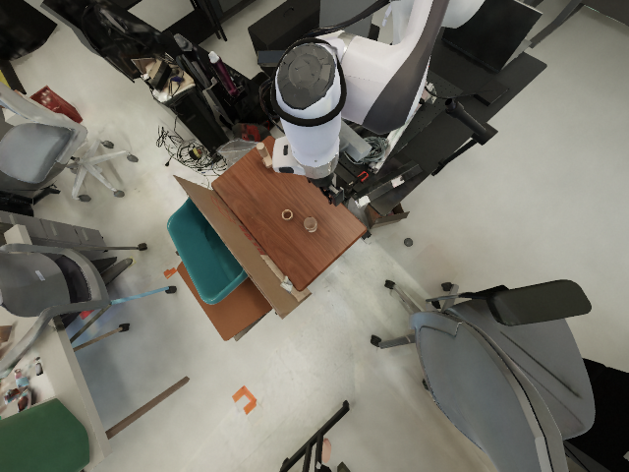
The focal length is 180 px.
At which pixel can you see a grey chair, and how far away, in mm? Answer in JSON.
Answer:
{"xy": [523, 360], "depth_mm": 713}

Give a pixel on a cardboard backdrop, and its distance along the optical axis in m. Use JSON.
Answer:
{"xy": [250, 255], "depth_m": 0.618}

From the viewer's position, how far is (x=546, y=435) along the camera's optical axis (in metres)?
0.27

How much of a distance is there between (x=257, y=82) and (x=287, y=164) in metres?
1.92

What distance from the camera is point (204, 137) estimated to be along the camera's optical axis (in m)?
1.51

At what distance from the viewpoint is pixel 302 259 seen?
26.97 inches

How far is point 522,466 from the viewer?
0.991 feet

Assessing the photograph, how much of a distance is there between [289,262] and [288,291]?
108 mm

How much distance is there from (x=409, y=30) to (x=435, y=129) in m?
0.72

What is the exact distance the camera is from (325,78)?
0.20 metres

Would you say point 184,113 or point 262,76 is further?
point 262,76

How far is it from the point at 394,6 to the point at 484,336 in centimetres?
88.6

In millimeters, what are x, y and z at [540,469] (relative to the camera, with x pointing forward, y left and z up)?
(259, -317, -329)

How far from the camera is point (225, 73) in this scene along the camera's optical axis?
113.2cm

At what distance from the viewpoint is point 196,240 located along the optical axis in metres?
0.82

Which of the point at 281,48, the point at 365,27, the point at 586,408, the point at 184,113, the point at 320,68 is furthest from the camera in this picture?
the point at 281,48

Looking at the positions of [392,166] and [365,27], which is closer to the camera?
[392,166]

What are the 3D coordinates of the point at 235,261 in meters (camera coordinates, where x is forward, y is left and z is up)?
(0.846, 0.363, -0.115)

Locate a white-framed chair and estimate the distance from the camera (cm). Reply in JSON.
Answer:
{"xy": [17, 105], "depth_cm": 109.1}

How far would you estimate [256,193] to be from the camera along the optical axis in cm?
76.2
